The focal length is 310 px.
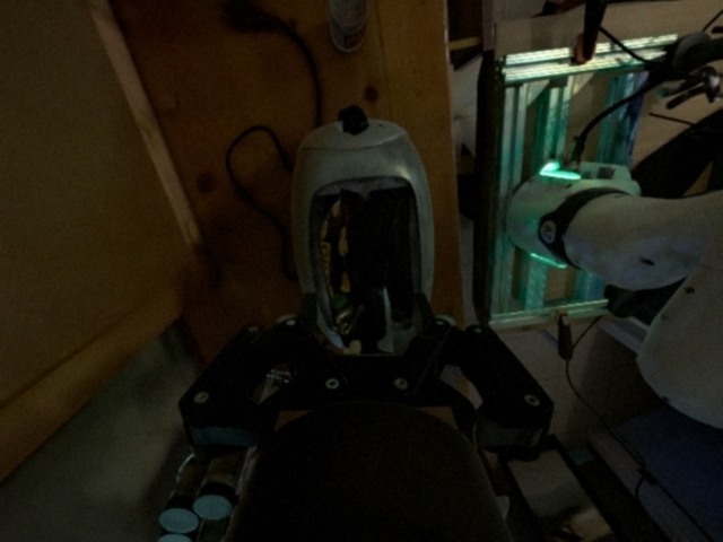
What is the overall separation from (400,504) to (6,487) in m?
0.401

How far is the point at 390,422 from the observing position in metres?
0.078

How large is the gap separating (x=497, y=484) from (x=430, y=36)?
1.836 metres

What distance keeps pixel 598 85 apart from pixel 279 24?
0.536 m

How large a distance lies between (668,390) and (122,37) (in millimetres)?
696

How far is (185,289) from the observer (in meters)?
0.416

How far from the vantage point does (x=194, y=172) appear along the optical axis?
438 millimetres

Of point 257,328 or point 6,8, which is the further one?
point 6,8

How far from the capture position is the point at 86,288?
0.278m

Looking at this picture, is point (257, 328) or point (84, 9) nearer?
point (257, 328)

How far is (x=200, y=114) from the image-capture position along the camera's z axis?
0.410 meters

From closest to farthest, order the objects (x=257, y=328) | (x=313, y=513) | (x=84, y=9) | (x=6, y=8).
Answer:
(x=313, y=513), (x=257, y=328), (x=6, y=8), (x=84, y=9)

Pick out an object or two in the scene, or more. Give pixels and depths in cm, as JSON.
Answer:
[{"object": "power cord", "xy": [238, 17], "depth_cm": 35.8}]

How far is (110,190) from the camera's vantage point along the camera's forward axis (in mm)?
319

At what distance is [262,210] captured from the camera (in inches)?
17.74

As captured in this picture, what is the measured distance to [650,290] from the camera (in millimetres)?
492

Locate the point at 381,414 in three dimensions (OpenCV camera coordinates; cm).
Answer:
(0.5, 3.7, 8.0)

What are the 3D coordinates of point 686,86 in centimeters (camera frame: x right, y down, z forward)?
(53.5, -30.4, 50.5)
